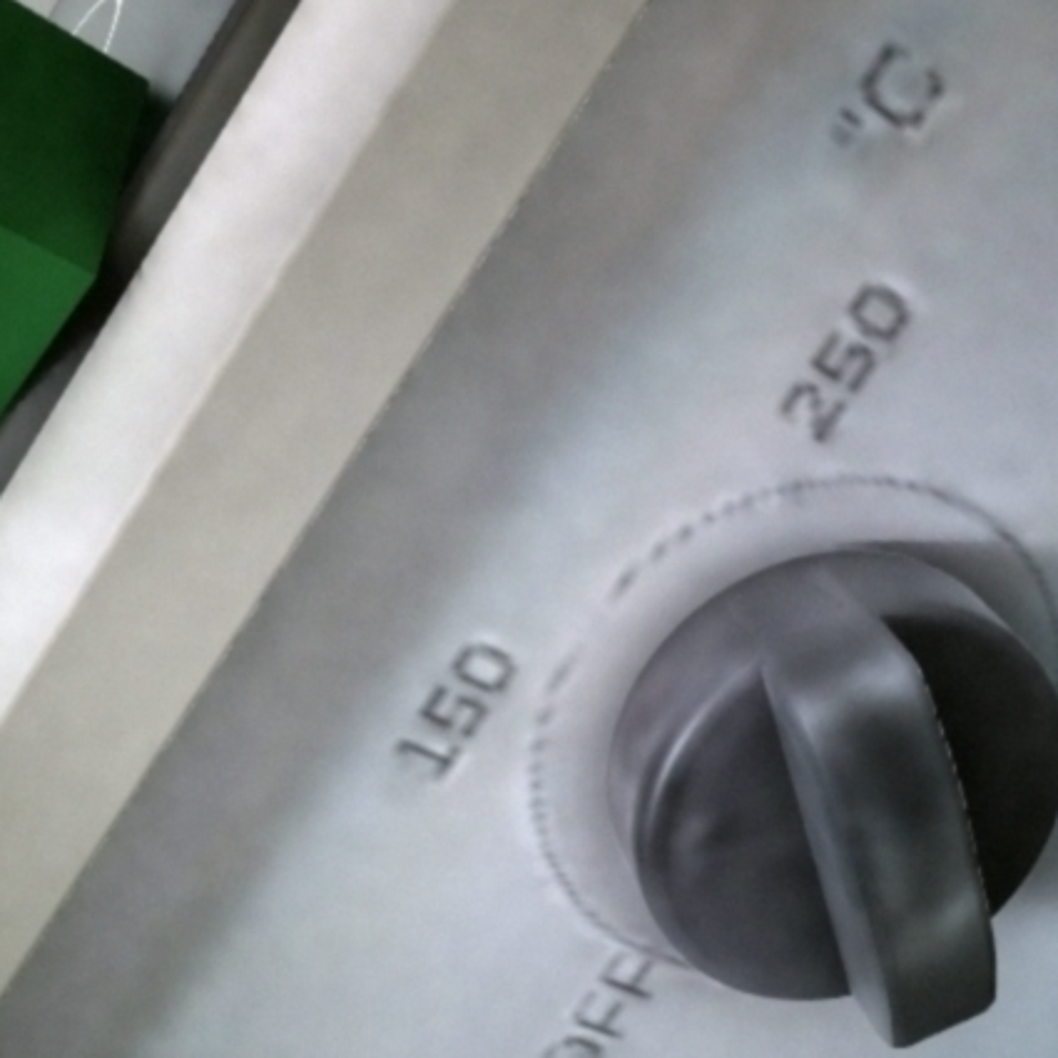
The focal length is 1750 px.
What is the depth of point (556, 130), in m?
0.119
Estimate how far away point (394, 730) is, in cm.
14.7
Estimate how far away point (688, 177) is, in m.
0.135
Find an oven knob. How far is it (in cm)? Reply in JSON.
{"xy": [877, 700], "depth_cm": 13.4}
